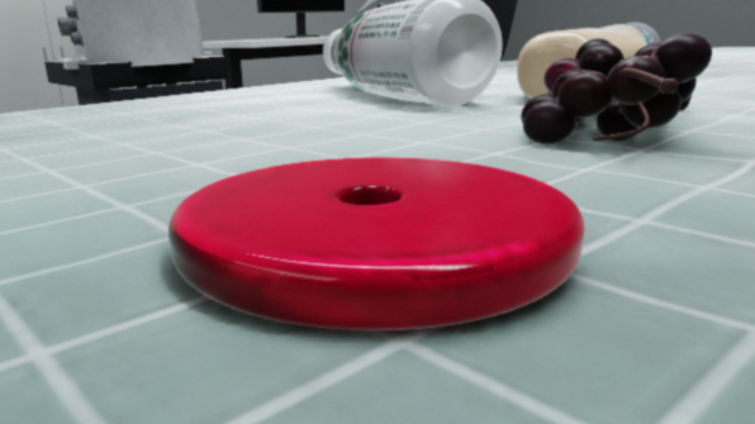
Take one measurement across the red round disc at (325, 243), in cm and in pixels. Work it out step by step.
True span ≈ 8.2 cm
Edge pixels: (170, 243), (582, 243)
Span in the image = 582 - 170 = 412 px
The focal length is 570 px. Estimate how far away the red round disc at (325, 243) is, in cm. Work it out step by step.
Distance = focal length · true span / span in the image = 570 · 8.2 / 412 = 11.3 cm
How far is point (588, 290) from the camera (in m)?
0.12
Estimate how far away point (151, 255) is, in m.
0.14
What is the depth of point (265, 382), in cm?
8.7
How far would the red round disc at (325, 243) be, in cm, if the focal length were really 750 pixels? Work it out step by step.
Distance = focal length · true span / span in the image = 750 · 8.2 / 412 = 14.9 cm
